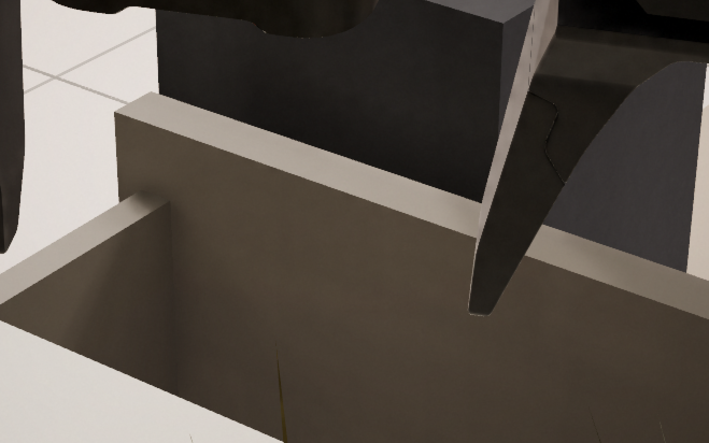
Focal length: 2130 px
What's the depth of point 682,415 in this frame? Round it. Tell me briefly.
The picture puts point 682,415 at a depth of 59 centimetres.
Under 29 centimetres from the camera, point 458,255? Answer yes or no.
no
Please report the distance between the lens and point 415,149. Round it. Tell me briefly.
From the lens, point 415,149 is about 68 centimetres away.
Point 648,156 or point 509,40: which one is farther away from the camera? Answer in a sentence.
Of point 648,156 and point 509,40, the more remote from the camera is point 648,156.
